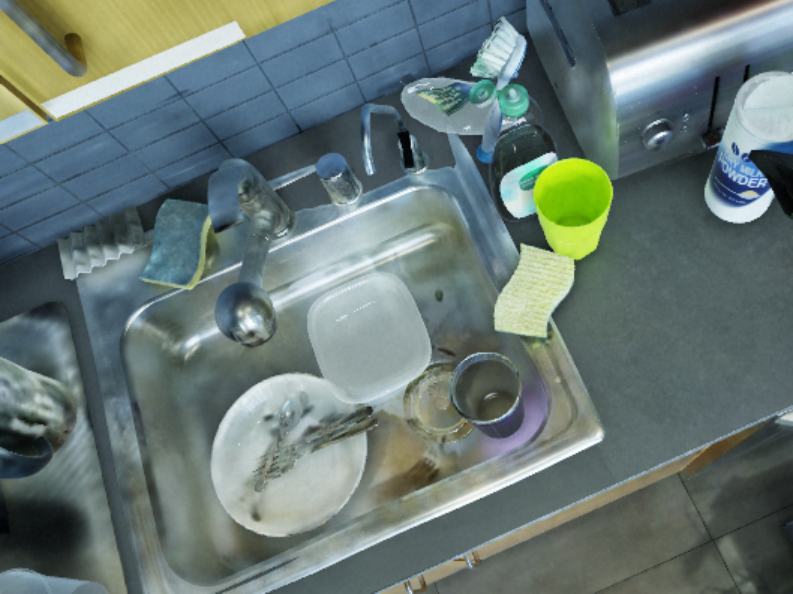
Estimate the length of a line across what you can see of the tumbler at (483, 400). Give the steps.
Actual size ≈ 8.2 cm
Edge pixels: (465, 419), (516, 368)
Size in pixels = sqrt((516 - 465)^2 + (419 - 368)^2) = 72 px
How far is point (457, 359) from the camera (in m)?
0.979
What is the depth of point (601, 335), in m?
0.833
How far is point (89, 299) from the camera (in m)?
0.935
